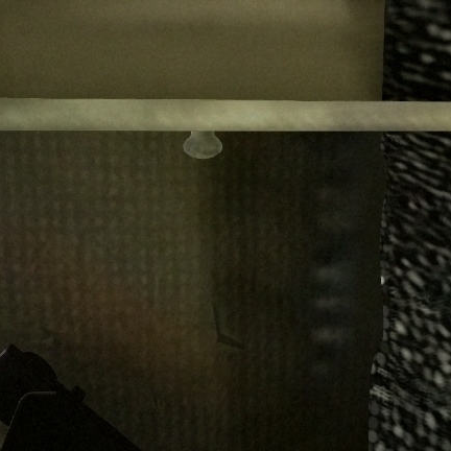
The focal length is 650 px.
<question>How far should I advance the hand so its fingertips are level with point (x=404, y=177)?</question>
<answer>23 cm</answer>
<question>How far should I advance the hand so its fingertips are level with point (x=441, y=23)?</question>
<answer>18 cm</answer>
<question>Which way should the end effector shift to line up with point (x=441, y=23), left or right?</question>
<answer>Right</answer>
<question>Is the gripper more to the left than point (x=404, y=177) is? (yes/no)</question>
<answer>Yes</answer>
